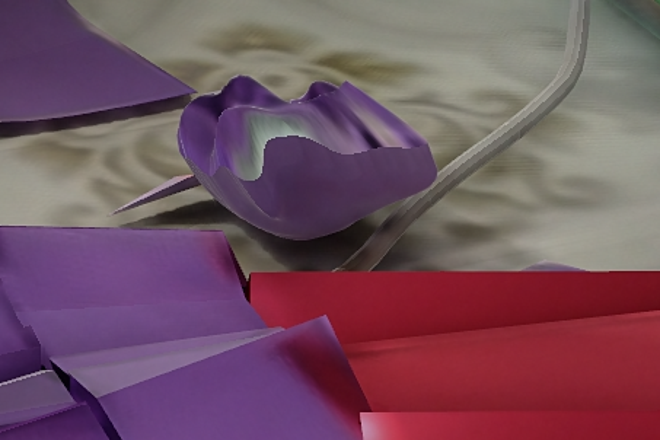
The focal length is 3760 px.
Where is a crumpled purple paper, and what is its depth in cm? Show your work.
Pixel: (264, 144)
Opposite edges: (179, 152), (436, 166)
Apparent span = sqrt((436 - 179)**2 + (166 - 152)**2) = 257 px
Physical span ~ 6.5 cm
Distance = focal length * physical span / apparent span = 3760 * 6.5 / 257 = 95.1 cm
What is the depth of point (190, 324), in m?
0.840
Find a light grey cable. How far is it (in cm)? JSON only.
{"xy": [356, 262], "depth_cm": 92.1}
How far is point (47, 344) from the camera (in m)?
0.828
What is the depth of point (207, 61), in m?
1.024
